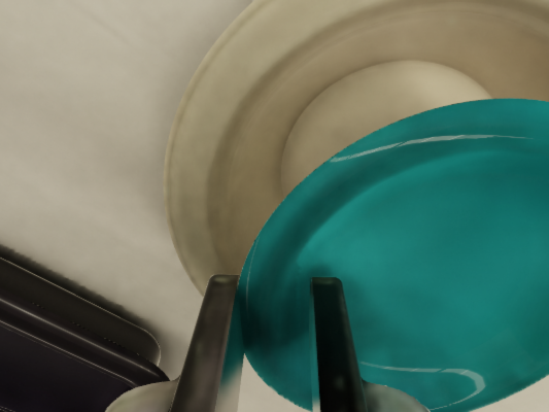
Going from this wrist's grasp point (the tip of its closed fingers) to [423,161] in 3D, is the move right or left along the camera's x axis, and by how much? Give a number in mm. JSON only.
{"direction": "right", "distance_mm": 27}

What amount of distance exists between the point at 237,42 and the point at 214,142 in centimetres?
2.8

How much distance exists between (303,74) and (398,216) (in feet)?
0.178

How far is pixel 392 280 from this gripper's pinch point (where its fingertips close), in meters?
0.030

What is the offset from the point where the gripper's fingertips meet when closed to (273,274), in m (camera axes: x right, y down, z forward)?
(-0.001, -0.010, -0.013)

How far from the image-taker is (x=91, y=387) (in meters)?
0.228

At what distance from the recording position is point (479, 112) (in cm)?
6.3

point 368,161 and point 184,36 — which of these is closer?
point 368,161

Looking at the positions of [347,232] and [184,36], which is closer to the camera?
[347,232]

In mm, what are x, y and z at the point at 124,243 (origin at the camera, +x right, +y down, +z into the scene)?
(-68, 17, 173)

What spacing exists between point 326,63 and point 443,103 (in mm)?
48

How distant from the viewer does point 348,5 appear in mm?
86

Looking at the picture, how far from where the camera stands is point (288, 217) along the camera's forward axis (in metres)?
0.071

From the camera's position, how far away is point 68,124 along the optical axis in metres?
0.145

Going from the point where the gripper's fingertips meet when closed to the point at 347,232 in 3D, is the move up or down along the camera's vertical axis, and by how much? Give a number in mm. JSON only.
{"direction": "up", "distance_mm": 18}

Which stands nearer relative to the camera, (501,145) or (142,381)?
(501,145)

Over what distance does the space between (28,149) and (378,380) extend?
0.503 feet

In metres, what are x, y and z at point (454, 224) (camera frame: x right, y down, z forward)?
(0.043, 0.004, 0.086)

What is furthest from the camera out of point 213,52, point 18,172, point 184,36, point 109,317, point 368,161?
point 109,317

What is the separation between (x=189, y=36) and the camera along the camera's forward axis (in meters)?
0.127

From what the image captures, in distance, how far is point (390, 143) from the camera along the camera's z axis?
65 mm

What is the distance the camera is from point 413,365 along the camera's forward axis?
0.362 feet

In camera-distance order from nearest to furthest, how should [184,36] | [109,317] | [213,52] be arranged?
[213,52]
[184,36]
[109,317]

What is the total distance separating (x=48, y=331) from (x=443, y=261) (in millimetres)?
157

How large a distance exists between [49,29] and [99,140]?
0.130 feet

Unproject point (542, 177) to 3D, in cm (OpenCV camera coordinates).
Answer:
(5.6, -0.6, 7.6)

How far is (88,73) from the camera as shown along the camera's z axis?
0.443ft
